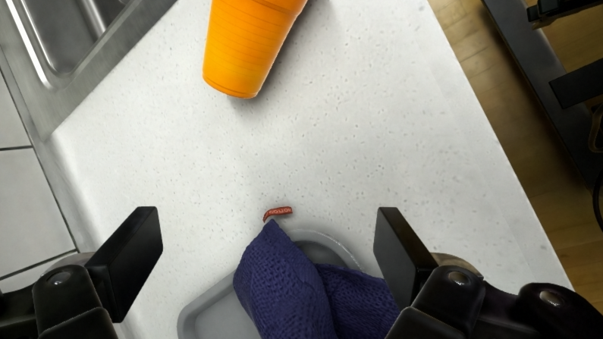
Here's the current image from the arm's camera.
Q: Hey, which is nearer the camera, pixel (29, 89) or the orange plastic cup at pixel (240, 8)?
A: The orange plastic cup at pixel (240, 8).
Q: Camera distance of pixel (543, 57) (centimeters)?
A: 84.4 cm.
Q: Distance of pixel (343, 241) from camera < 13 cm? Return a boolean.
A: False
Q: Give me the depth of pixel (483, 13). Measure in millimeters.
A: 946 mm.
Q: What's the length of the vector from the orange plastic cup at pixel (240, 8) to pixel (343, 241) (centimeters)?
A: 23.4 cm.
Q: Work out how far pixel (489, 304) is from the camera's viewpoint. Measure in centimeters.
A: 8.0 cm.
